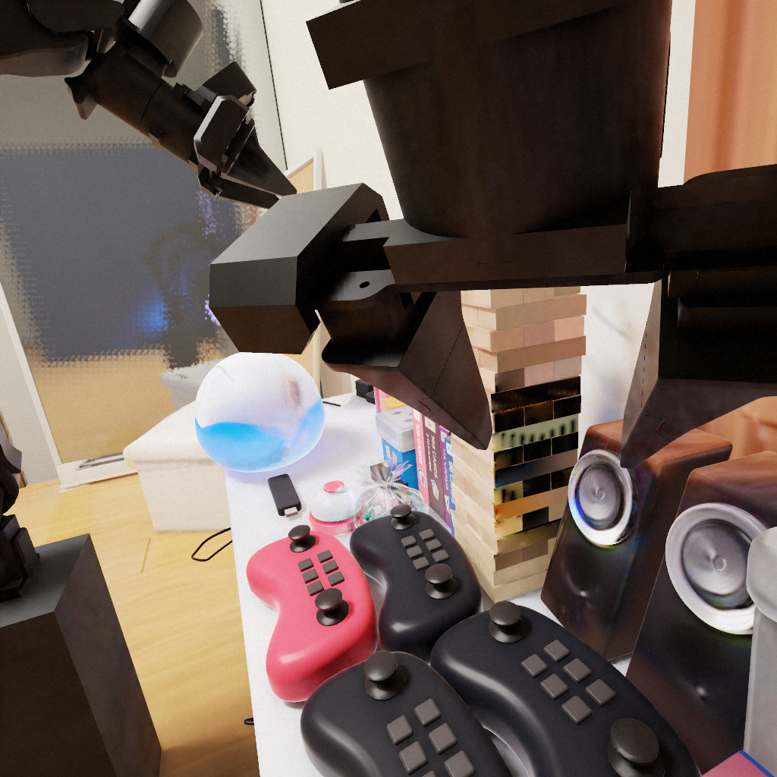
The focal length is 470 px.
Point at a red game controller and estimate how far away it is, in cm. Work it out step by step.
Pixel: (314, 571)
Edges: (277, 617), (372, 598)
Size in the image = sqrt((372 - 277)**2 + (617 - 598)**2) = 97 px
Physical size ~ 7.1 cm
Depth = focal length * physical size / size in the image = 470 * 7.1 / 97 = 34.4 cm
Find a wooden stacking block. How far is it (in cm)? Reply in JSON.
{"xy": [477, 333], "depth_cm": 33.7}
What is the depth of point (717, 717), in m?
0.238
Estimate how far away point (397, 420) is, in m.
0.547
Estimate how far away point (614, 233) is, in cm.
8.2
